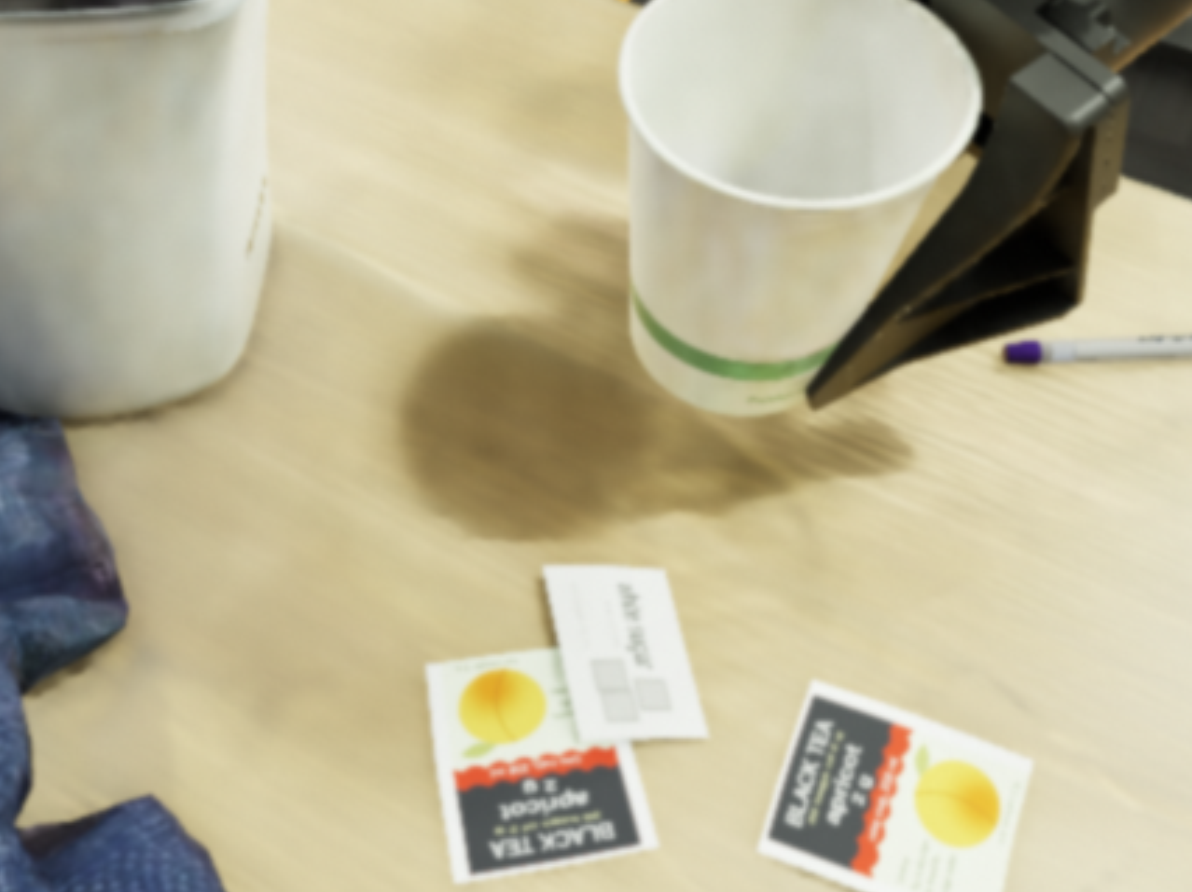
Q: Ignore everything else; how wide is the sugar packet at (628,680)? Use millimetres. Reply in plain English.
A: It measures about 39 mm.
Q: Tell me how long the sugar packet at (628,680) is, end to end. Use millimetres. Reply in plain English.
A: About 56 mm, I think.
